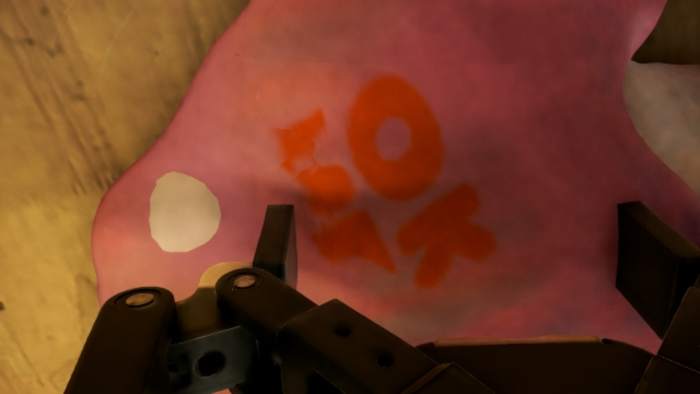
1. How far are the pincers' tips from the point at (189,25)? (in millimeters)
Roughly 105 mm.
2. How far are the pincers' tips from the point at (92,119)? (in millimeters)
Roughly 128 mm.
3. How far are the pincers' tips from the point at (51,9)? (in millimeters)
Roughly 143 mm.
